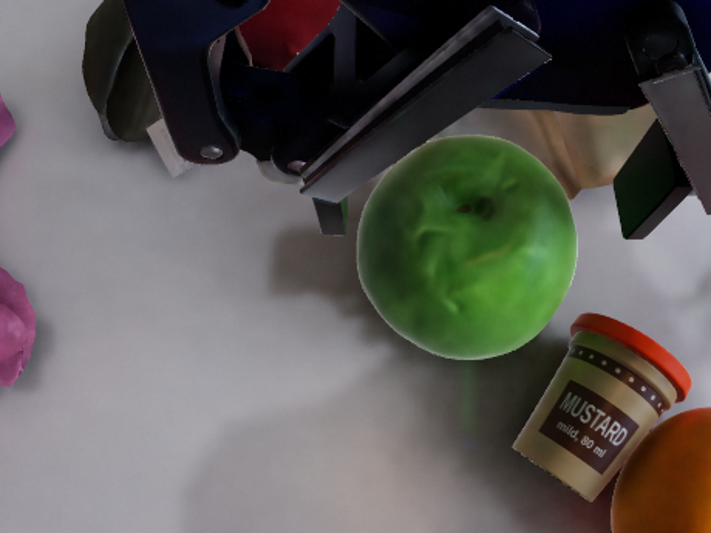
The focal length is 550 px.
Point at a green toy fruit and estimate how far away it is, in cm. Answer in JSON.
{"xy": [509, 261], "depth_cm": 15.4}
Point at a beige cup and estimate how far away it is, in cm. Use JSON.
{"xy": [603, 396], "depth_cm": 16.5}
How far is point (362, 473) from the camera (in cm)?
20.3
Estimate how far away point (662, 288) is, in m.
0.220
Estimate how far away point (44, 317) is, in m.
0.231
